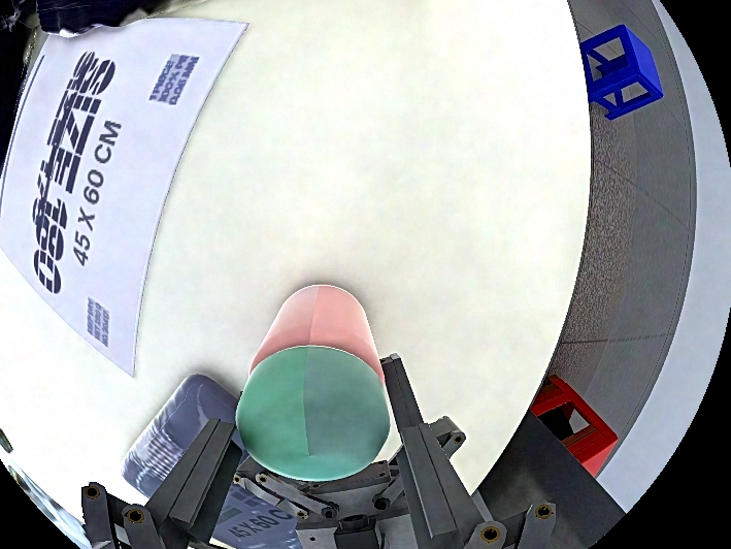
<question>How far is the spot at (x=212, y=391) in front of your fingers, counting only the direction they point in inches? No need to be exact.</question>
<answer>4 inches</answer>
<question>How far is the spot at (x=322, y=340) in front of your fingers, counting only the direction they point in inches? No need to be exact.</question>
<answer>1 inch</answer>
<question>How far is the spot at (x=84, y=328) in front of your fingers, counting only the direction they point in inches? No need to be exact.</question>
<answer>5 inches</answer>
<question>is the spot at (x=212, y=391) left of the jaws
True or false?</question>
<answer>true</answer>
<question>Based on the wrist camera image, which vertical direction must the end effector shift to point directly at the spot at (x=322, y=340)?</question>
<answer>up</answer>
<question>lateral offset of the spot at (x=84, y=328) from the gripper fingers in inches? No need to be exact.</question>
<answer>13 inches to the left</answer>
